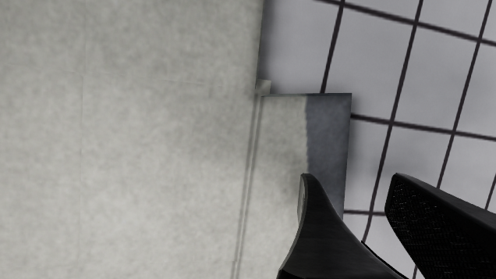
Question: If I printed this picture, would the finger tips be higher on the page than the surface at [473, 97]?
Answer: No

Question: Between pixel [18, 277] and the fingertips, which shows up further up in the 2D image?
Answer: The fingertips

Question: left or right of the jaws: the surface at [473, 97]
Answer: Right

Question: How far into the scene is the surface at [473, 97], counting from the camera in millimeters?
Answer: 143 mm

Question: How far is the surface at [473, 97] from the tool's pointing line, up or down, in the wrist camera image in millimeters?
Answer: 32 mm up

